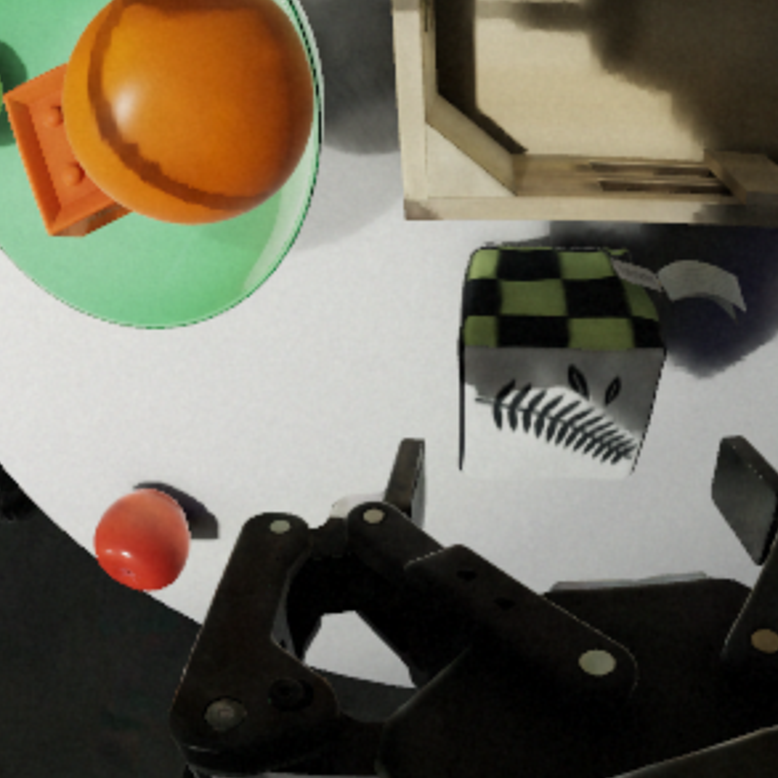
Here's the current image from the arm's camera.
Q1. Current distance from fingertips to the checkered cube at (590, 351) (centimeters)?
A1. I'd put it at 4.1 centimetres.

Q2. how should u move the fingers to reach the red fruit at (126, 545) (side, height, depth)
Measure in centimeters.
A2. Shift 27.0 centimetres to the left, 15.6 centimetres down and 12.1 centimetres forward.

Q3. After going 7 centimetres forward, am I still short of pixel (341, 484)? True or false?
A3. true

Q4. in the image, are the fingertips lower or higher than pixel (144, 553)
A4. The fingertips are higher in the image.

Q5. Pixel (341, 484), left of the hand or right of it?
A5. For pixel (341, 484), it's left.

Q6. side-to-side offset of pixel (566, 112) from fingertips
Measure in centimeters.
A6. 0.9 centimetres to the right or so.

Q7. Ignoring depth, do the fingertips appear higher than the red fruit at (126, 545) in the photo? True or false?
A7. True.

